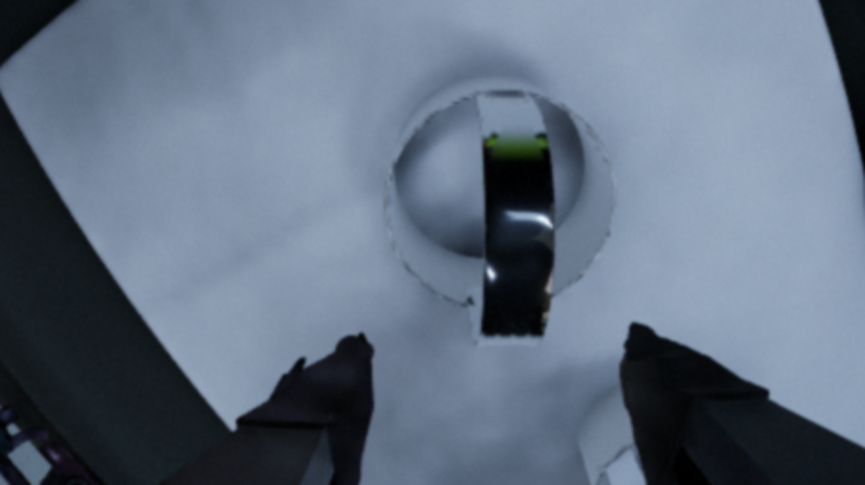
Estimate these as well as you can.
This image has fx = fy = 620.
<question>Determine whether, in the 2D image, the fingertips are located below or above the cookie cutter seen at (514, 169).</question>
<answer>Below</answer>
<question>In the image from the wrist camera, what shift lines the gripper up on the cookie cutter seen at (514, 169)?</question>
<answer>Right: 5 mm; up: 19 mm</answer>
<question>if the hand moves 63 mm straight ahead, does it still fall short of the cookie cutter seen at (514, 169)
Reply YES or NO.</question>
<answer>NO</answer>
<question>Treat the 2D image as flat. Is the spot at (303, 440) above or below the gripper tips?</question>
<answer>Below</answer>
